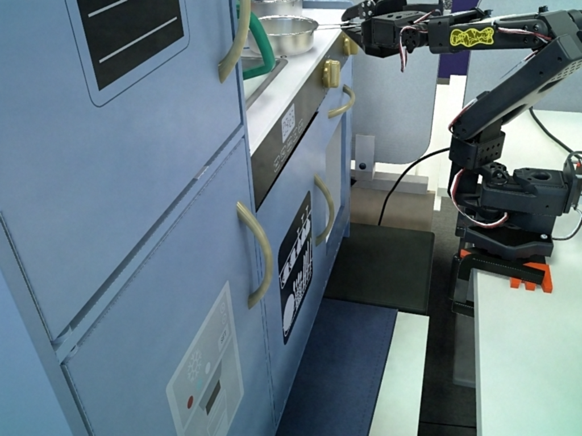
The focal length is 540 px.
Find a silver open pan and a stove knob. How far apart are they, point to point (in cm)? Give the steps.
Silver open pan: pixel (297, 36), depth ≈ 69.2 cm
Stove knob: pixel (333, 70), depth ≈ 74.4 cm
Gap in the image plane ≈ 5.8 cm
Depth gap = 74.4 − 69.2 = 5.2 cm
Distance = √(gap in the image plane² + depth gap²) = √(5.8² + 5.2²) = 7.8 cm
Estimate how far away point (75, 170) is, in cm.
25.9
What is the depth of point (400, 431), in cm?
77.1
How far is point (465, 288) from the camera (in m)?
0.589
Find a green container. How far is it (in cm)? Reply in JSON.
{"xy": [265, 45], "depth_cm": 57.7}
